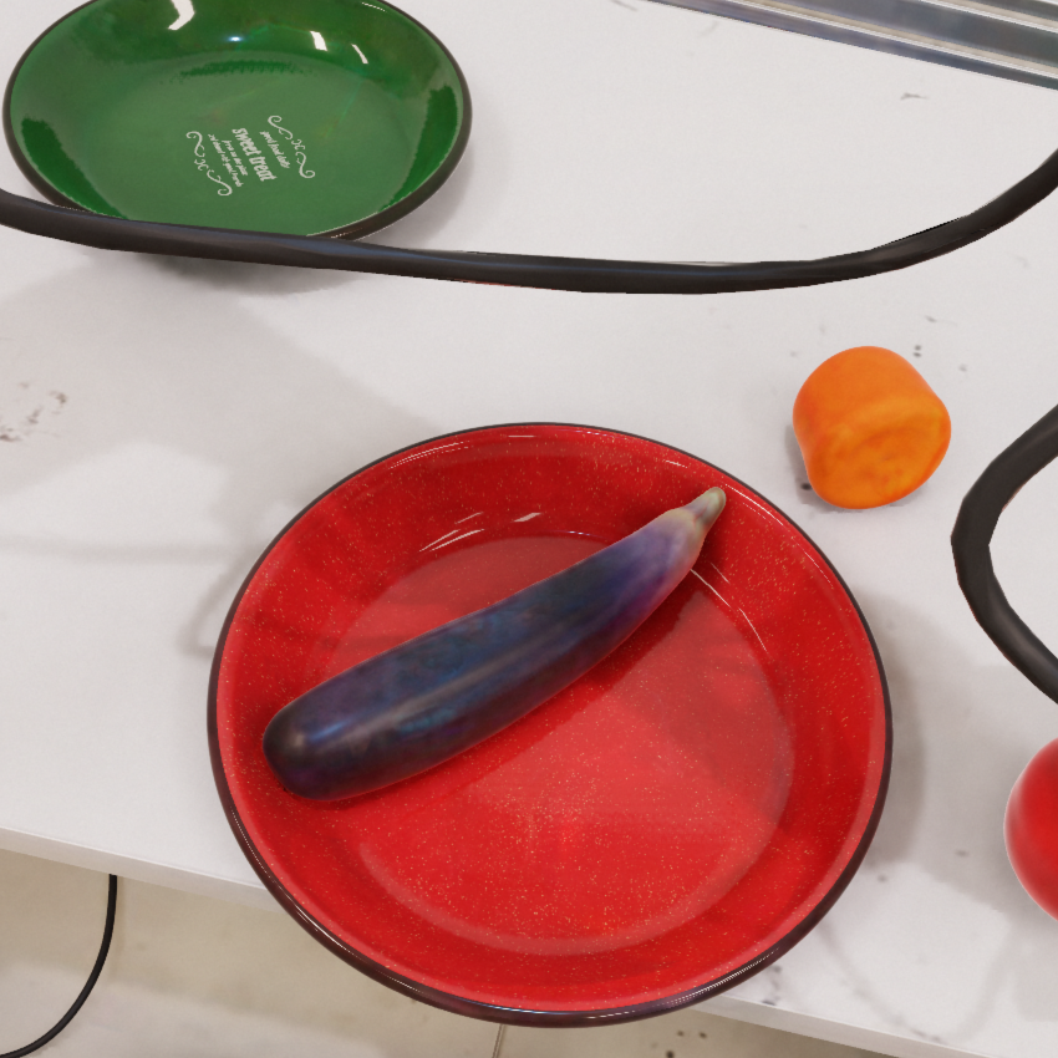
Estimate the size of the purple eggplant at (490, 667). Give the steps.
True size ≈ 17.8 cm
Edge pixels: (275, 775), (692, 567)
Apparent size = sqrt((692 - 275)^2 + (775 - 567)^2) = 466 px
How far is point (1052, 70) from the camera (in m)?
0.801
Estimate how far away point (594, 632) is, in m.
0.418
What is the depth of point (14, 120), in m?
0.531
